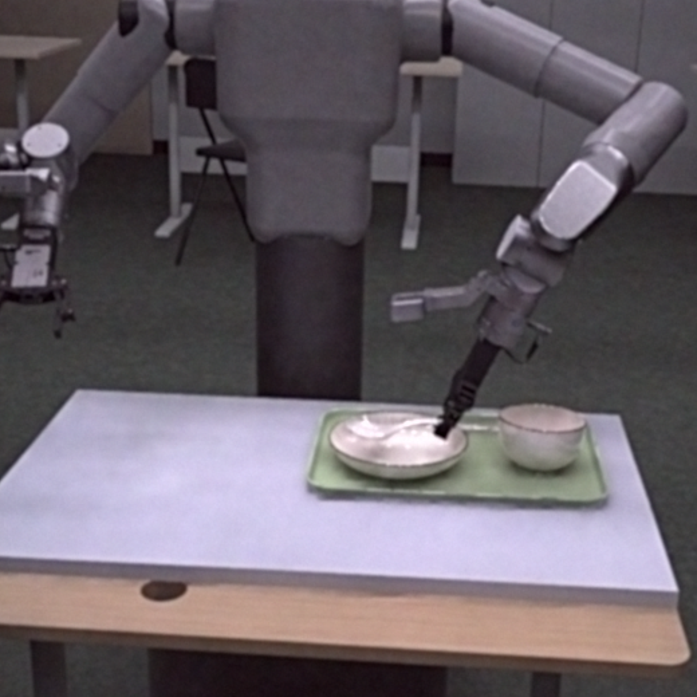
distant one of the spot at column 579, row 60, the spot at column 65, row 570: the spot at column 579, row 60
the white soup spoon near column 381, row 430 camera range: 1.57 metres
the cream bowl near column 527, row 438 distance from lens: 1.50 metres
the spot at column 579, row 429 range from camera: 1.51 metres
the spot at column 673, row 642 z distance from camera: 1.22 metres
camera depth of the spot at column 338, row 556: 1.34 metres
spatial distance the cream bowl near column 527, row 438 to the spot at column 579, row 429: 0.07 metres
